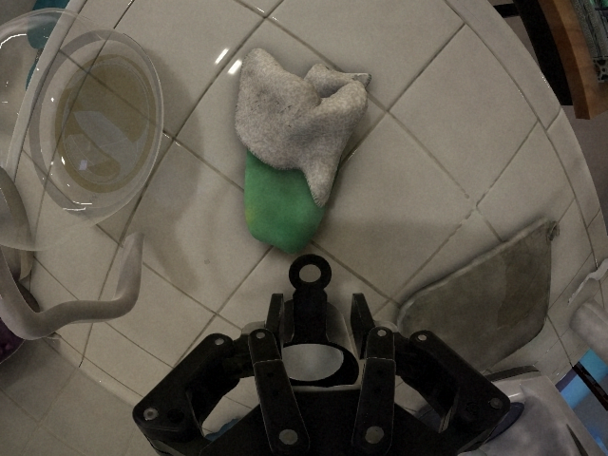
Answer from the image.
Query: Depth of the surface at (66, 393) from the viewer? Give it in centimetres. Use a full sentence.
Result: In camera coordinates, the surface at (66, 393) has a depth of 22.5 centimetres.
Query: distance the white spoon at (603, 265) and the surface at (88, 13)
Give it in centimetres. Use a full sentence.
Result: The surface at (88, 13) lies at a distance from the white spoon at (603, 265) of about 67.3 centimetres.
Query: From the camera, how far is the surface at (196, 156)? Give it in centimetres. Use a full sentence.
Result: The estimated depth of the surface at (196, 156) from the camera is 19.1 centimetres.
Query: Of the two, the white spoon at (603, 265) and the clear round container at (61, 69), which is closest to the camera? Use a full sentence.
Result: From the camera's viewpoint, the closer of the white spoon at (603, 265) and the clear round container at (61, 69) is the clear round container.
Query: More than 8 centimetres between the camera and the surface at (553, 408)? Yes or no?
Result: yes
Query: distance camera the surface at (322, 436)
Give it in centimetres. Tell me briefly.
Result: The surface at (322, 436) is at a depth of 7.0 centimetres.
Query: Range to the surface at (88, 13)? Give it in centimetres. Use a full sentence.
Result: In this image, the depth of the surface at (88, 13) is roughly 13.9 centimetres.
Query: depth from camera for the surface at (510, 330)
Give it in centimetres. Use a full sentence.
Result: The surface at (510, 330) appears at a camera distance of 24.5 centimetres.
